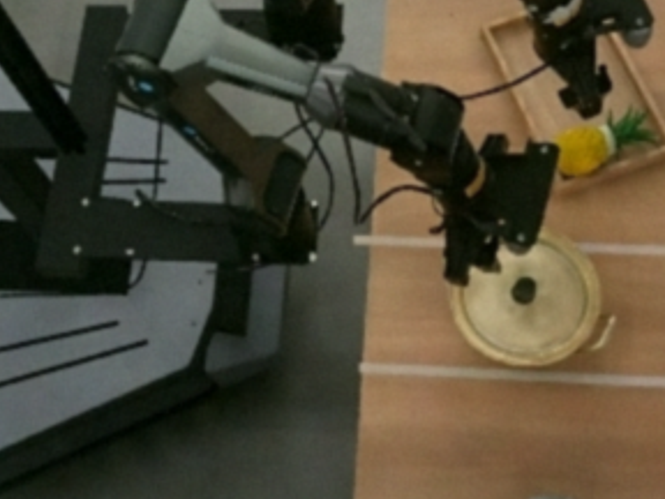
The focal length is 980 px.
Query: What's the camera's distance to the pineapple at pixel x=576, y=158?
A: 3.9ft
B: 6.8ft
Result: A
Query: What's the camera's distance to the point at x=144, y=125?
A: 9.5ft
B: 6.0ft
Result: B
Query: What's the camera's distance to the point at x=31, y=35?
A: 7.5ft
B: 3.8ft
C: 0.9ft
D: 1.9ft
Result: A
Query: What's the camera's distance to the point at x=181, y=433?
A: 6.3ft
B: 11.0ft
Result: A
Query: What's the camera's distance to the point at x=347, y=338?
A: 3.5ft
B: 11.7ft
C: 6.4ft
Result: C
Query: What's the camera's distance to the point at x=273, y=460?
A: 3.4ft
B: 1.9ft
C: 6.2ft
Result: C
